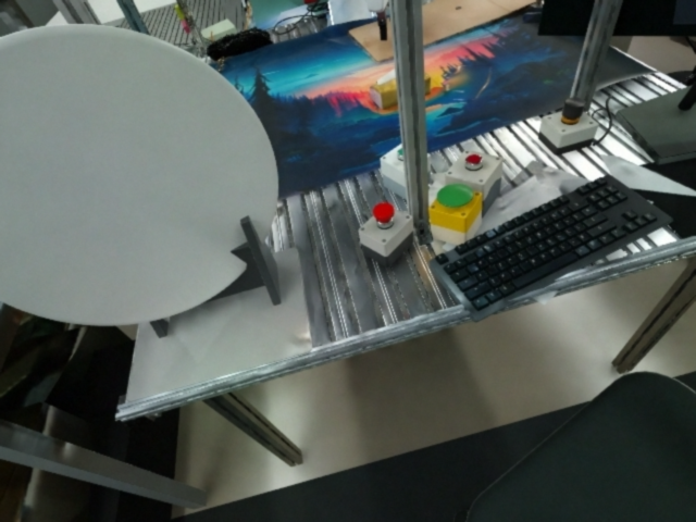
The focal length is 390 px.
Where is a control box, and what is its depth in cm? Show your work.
Pixel: (569, 126)
Edges: (557, 113), (582, 148)
Size in pixels = √((582 − 557)² + (148 − 113)²) = 43 px
True size ≈ 8.6 cm
Distance = focal length × true size / size in pixels = 390 × 8.6 / 43 = 78.0 cm
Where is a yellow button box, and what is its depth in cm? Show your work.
Pixel: (454, 225)
Edges: (455, 184), (455, 244)
Size in pixels = 244 − 184 = 60 px
True size ≈ 10.2 cm
Distance = focal length × true size / size in pixels = 390 × 10.2 / 60 = 66.3 cm
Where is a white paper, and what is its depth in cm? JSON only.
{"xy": [635, 181], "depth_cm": 68.2}
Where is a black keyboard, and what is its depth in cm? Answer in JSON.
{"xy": [488, 259], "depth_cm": 60.7}
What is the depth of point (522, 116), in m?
0.860
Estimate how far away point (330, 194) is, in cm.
82.3
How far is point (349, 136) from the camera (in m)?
0.944
